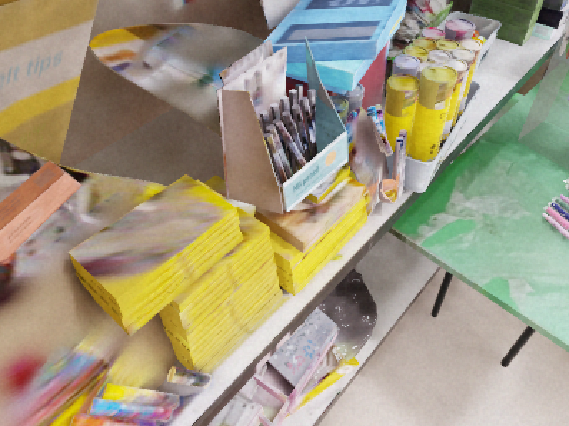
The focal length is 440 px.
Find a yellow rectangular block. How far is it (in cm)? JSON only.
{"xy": [169, 262], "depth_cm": 42.7}
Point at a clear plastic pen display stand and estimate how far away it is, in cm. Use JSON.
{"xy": [556, 122], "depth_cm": 98.5}
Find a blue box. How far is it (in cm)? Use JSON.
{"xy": [369, 6], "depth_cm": 65.8}
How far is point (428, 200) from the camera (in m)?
0.971
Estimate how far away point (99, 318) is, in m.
0.468
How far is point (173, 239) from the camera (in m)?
0.442
